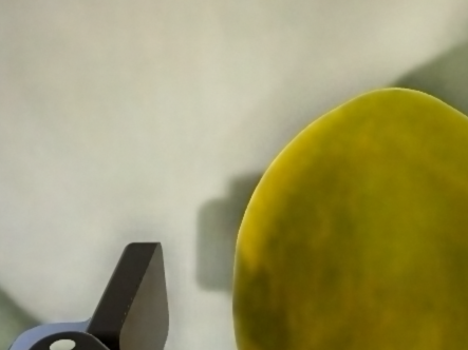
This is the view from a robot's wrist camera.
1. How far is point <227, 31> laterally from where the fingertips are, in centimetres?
left: 3.1 centimetres
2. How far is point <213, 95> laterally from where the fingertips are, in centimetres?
left: 3.5 centimetres
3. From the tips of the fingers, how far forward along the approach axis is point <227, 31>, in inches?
0.3 inches
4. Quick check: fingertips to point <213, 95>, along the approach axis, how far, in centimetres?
0.6 centimetres
